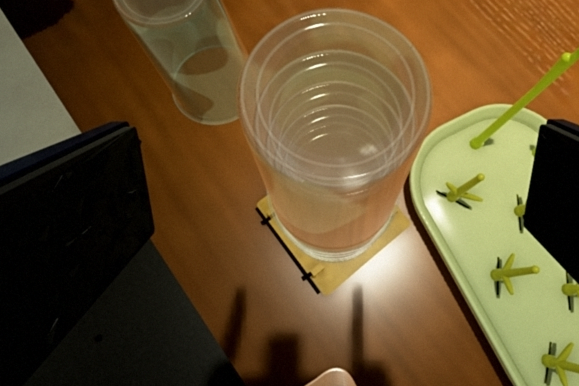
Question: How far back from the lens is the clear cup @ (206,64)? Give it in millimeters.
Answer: Approximately 329 mm

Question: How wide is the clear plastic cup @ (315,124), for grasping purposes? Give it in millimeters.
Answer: Approximately 66 mm

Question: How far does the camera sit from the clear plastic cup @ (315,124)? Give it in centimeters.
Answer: Approximately 13.9 cm

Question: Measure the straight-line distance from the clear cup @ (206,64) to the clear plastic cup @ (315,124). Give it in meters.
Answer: Approximately 0.229 m

